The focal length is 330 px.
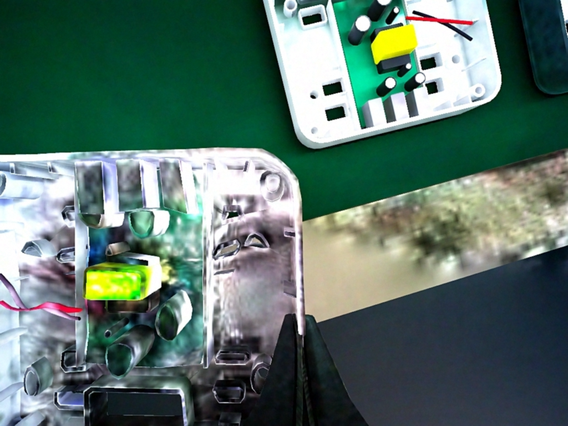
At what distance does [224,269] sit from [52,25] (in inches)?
6.21

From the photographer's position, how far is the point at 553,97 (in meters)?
0.176

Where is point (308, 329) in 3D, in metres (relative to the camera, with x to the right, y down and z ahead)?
(0.007, 0.033, 0.093)

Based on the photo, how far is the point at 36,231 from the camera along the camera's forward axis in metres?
0.111

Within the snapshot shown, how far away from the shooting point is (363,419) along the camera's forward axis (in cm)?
6.3

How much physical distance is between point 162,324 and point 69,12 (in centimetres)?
16.8

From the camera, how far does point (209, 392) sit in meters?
0.112

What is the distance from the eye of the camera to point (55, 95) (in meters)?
0.166

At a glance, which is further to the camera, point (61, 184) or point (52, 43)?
point (52, 43)

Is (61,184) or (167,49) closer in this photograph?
(61,184)

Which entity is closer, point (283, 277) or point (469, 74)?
point (283, 277)

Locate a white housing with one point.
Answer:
(369, 99)

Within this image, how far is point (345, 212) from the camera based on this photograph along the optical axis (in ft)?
0.557

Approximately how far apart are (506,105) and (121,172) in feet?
0.627

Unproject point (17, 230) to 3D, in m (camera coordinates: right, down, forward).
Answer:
(-0.091, 0.006, 0.111)

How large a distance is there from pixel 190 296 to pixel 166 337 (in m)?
0.016

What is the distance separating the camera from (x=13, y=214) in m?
0.111

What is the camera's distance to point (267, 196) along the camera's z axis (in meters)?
0.096
